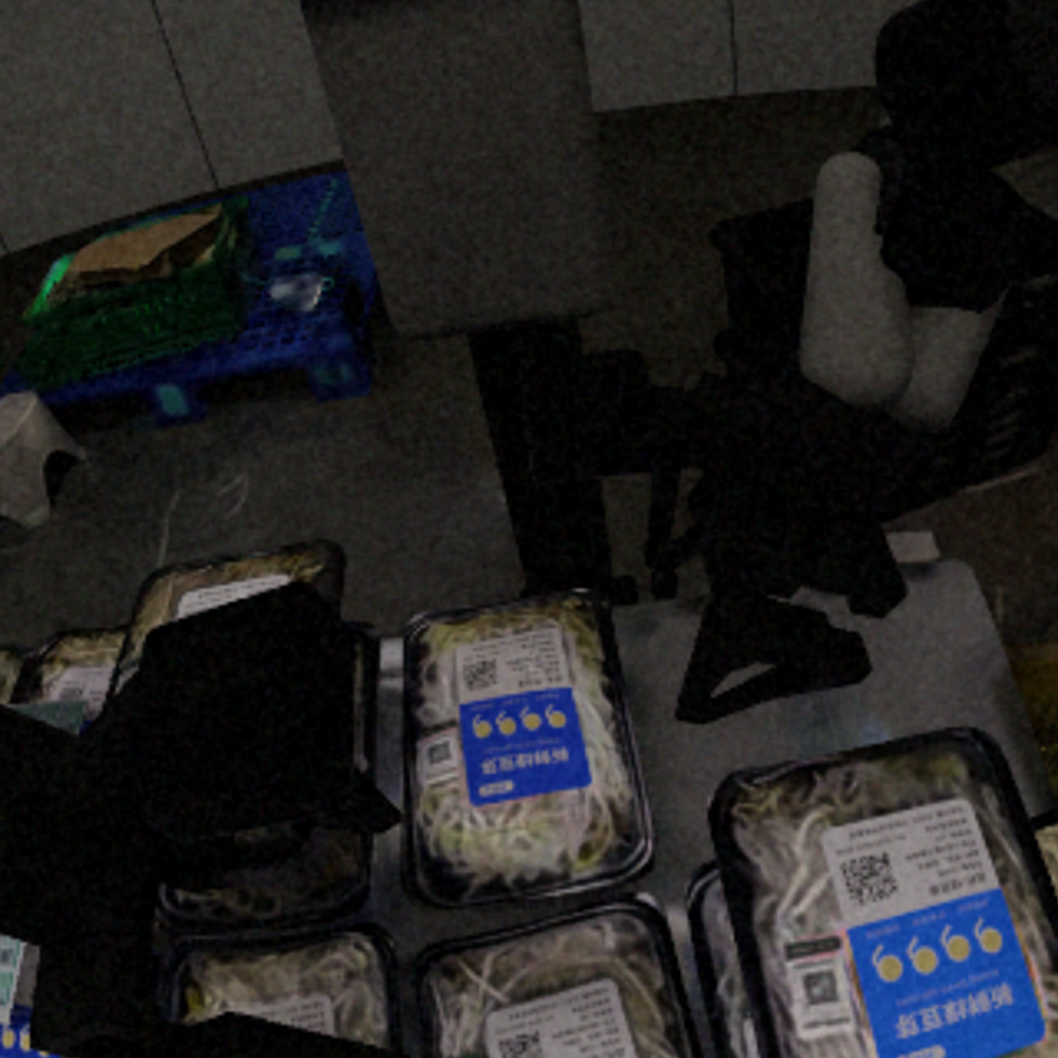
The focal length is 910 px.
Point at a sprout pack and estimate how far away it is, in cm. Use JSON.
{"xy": [537, 672], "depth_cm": 47.7}
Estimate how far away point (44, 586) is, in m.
1.816
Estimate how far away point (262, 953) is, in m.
0.405
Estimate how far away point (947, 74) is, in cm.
23.5
